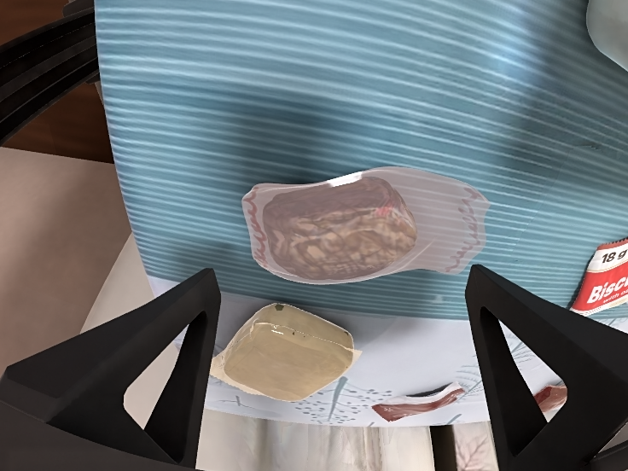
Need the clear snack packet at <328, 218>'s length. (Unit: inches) 3.5 in
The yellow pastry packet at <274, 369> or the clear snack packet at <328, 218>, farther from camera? the yellow pastry packet
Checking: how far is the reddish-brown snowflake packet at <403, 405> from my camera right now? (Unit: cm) 27.2 cm
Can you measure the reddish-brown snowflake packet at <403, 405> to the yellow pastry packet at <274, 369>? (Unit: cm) 16.0 cm
